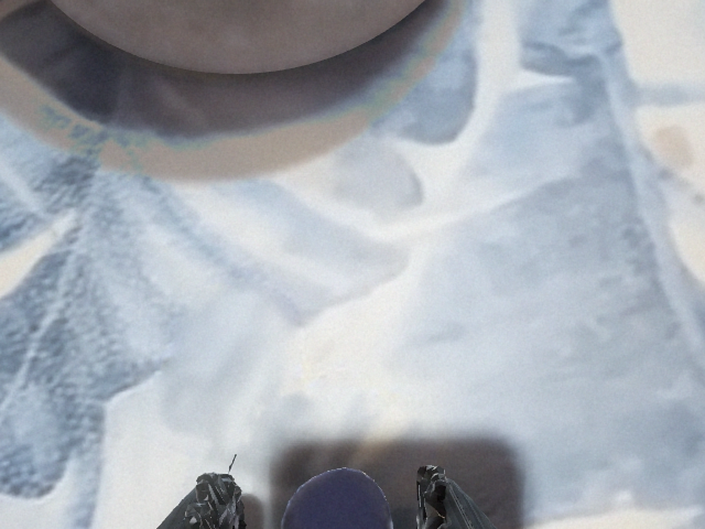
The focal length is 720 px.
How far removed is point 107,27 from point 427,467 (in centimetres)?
9.6

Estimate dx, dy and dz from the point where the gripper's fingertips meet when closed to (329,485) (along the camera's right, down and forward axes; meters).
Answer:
(0.000, 0.004, 0.025)

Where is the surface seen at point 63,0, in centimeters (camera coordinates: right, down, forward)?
(-5.2, -4.8, 13.1)

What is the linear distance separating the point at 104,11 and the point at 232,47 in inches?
0.88

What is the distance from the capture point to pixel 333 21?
0.415ft

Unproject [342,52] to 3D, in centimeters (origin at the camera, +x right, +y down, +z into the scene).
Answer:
(-0.2, -4.1, 13.9)

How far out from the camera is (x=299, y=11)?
0.120 meters

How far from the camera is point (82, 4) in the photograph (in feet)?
0.415

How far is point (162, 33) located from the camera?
126 mm

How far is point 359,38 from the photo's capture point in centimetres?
13.7

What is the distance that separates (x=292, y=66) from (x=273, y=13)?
0.020 meters

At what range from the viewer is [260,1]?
0.376ft

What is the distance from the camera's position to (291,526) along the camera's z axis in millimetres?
121

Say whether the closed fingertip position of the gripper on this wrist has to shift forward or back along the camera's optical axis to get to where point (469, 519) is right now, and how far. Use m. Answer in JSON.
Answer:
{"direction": "back", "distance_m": 0.017}

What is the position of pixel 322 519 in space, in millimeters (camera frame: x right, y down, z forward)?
(-5, 43, 122)

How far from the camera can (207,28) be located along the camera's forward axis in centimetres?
12.2

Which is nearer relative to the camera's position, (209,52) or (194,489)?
(194,489)

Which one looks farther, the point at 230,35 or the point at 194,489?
the point at 230,35

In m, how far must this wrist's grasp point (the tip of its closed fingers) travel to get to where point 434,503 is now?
0.019

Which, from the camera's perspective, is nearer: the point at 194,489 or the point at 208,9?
the point at 194,489

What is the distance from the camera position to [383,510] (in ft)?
0.400
